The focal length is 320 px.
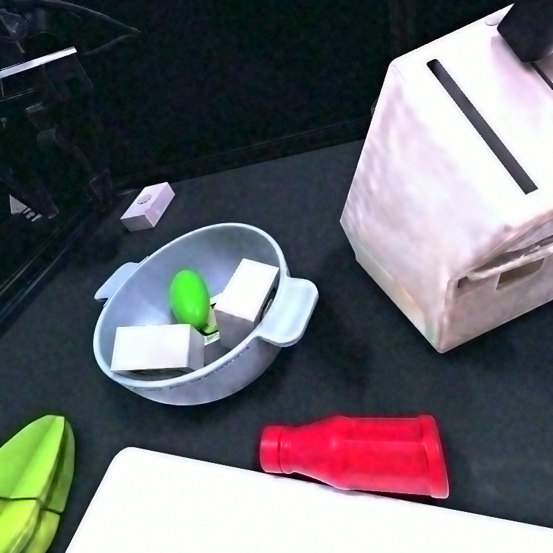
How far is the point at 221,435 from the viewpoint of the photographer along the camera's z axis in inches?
6.97

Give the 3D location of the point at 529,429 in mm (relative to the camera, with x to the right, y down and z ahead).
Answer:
(109, 66, 136)

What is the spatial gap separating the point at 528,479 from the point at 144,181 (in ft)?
1.65

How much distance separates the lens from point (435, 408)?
15.3 centimetres

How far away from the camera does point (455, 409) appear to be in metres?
0.15

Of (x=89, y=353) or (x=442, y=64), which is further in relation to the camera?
(x=89, y=353)

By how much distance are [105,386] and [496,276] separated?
24.9 cm

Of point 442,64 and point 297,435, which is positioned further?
point 297,435

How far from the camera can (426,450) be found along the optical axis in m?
0.12

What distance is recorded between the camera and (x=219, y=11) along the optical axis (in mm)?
319

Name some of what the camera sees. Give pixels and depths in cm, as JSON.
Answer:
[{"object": "red toy bottle", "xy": [379, 459], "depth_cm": 12.4}, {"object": "green oval toy", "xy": [186, 299], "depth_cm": 19.4}, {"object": "white block", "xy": [143, 213], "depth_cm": 36.2}]

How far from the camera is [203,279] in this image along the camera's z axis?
0.25 m

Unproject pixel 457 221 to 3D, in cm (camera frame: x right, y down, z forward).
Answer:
(5.9, -1.8, 10.3)

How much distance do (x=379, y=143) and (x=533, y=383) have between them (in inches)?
5.17

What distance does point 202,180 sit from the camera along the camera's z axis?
1.397ft

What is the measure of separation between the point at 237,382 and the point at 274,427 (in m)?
0.03

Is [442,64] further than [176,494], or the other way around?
[176,494]

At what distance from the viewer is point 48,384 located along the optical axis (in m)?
0.25
